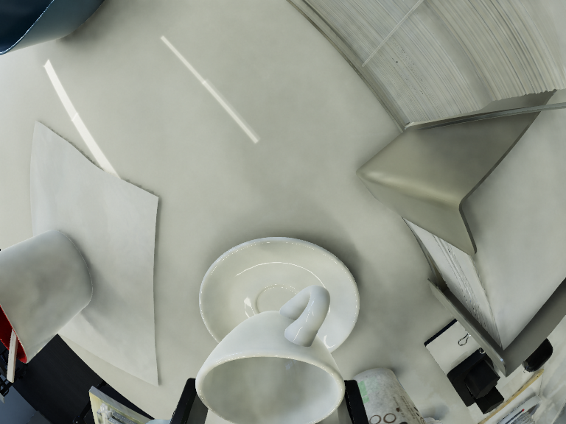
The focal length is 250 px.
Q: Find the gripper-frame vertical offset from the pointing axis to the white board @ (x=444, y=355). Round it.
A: down by 9 cm
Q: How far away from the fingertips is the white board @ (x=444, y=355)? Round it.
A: 22 cm
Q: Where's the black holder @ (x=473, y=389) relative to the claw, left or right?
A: right
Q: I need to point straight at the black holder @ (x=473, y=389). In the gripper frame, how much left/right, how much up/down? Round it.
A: right by 23 cm, then down by 14 cm
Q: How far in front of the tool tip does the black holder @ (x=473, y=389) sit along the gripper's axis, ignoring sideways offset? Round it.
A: 4 cm
